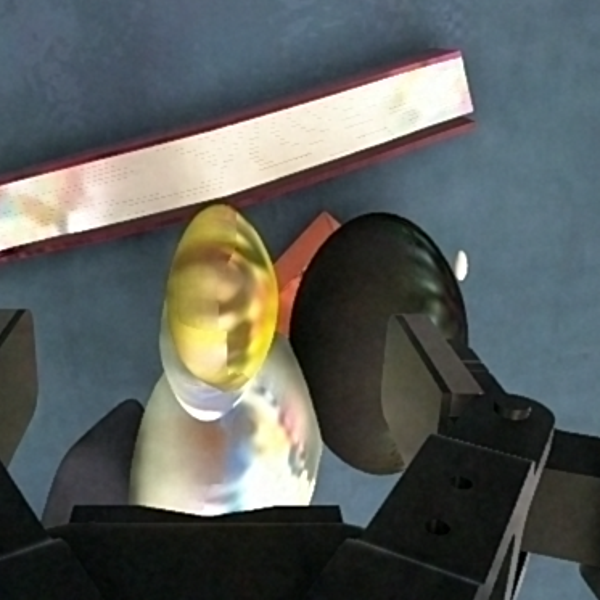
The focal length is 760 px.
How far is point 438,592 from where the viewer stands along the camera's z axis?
0.207ft

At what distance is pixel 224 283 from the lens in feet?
0.440

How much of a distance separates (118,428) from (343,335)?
0.211ft

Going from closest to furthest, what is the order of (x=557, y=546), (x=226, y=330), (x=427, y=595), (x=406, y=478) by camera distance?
(x=427, y=595) < (x=406, y=478) < (x=557, y=546) < (x=226, y=330)

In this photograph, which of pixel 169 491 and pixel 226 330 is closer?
pixel 226 330

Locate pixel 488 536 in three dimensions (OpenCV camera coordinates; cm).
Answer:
(1.8, 2.3, 7.5)

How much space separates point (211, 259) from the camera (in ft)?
0.442

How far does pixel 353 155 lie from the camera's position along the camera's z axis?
0.282 meters

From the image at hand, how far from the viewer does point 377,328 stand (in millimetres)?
202

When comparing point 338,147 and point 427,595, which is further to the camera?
point 338,147

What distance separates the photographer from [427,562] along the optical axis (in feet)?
0.231

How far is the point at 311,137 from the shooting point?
0.266 metres

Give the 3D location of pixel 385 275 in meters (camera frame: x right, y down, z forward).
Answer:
(0.023, -0.007, 0.205)

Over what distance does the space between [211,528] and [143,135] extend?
0.227 metres

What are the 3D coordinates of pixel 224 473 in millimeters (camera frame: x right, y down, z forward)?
(-18, 41, 177)

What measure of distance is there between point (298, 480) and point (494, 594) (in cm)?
11.9

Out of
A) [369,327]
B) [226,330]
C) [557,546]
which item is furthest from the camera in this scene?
[369,327]

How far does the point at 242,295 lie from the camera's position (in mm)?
137

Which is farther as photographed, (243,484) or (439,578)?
(243,484)

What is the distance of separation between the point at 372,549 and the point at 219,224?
0.087m

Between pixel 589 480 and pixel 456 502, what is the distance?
0.034 m

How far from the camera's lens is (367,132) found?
265 millimetres
